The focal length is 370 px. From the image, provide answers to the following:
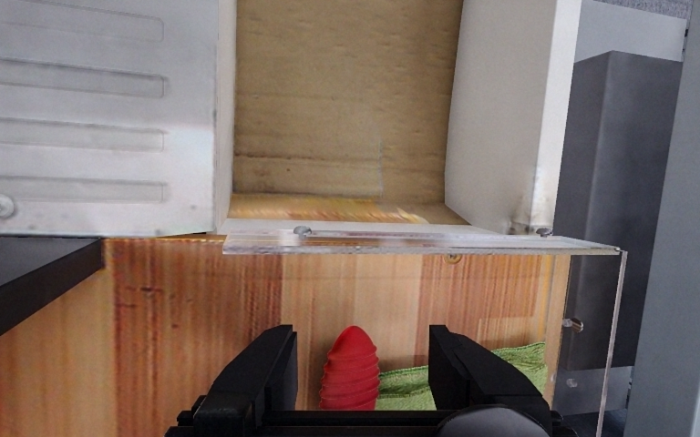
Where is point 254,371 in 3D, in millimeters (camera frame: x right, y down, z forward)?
(-26, 42, 103)

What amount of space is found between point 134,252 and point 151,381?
50 millimetres

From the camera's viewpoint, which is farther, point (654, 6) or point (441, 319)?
point (654, 6)

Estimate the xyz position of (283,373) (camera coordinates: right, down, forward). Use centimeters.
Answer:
(-1.9, 4.4, 10.5)

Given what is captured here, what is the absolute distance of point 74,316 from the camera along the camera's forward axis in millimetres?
132

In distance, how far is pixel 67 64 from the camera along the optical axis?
12.2 cm

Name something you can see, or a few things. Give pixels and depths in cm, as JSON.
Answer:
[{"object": "toddler fork", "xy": [357, 391], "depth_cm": 14.0}]

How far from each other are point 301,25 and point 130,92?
139mm

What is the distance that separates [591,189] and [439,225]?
0.878 ft

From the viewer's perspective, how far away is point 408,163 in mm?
265

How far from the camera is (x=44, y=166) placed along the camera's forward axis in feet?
0.407

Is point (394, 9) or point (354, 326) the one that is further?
point (394, 9)

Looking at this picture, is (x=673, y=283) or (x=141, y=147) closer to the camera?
(x=141, y=147)

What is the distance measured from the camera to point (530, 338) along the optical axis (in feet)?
0.592

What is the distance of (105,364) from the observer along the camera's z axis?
5.39 inches

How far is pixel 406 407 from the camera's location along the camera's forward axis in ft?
0.507

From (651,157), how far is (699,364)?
0.273m

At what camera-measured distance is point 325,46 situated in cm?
24.0
